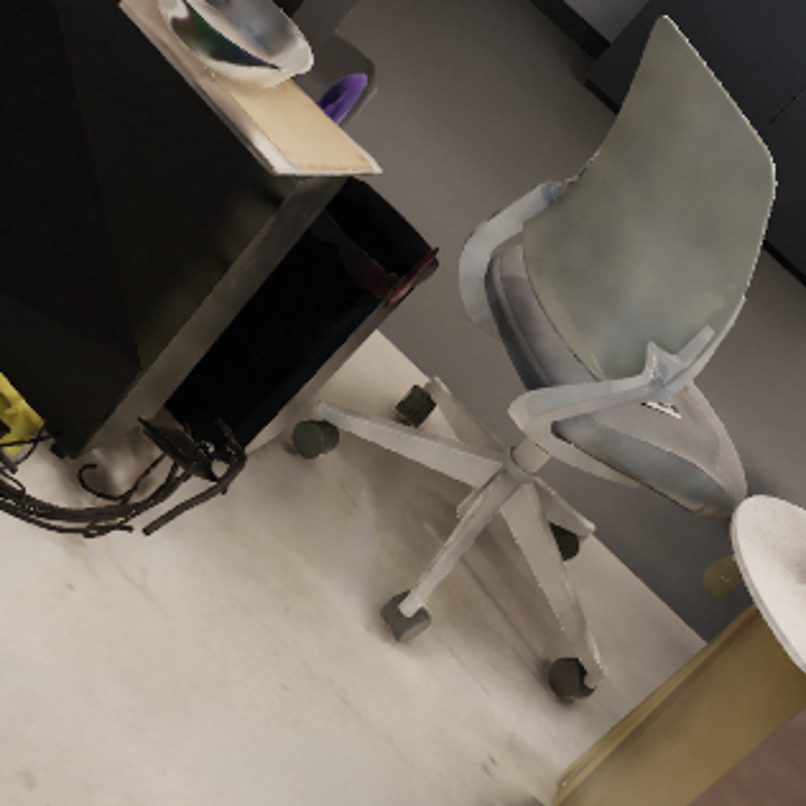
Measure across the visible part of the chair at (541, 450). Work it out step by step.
Real span ≈ 83.6 cm
Endpoints: (386, 624), (775, 188)
Span in pixels = √((775 - 386)² + (624 - 188)²) = 584 px
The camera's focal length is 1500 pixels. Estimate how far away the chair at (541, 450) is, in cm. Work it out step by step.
Depth = focal length × real span / span in pixels = 1500 × 83.6 / 584 = 214.7 cm
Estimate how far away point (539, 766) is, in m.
2.19
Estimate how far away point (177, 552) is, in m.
2.02
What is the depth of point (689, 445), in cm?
224.7
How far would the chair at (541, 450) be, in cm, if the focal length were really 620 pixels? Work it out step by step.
Depth = focal length × real span / span in pixels = 620 × 83.6 / 584 = 88.8 cm
